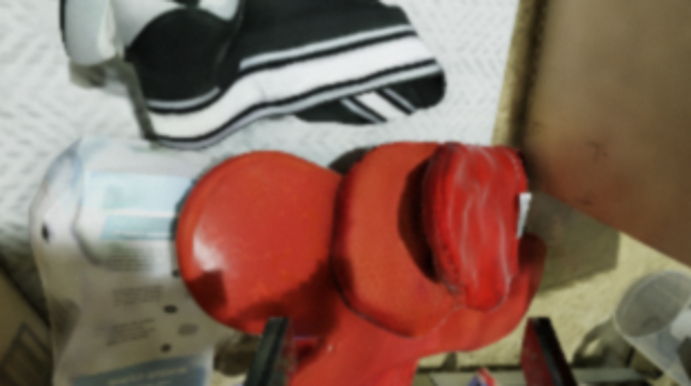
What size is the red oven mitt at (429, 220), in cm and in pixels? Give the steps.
True size ≈ 14.2 cm
Endpoints: (423, 336), (434, 141)
Size in the image = √((434 − 423)² + (336 − 141)²) = 195 px
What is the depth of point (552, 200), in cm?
46.2
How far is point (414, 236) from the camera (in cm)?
28.9
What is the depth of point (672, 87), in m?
0.267
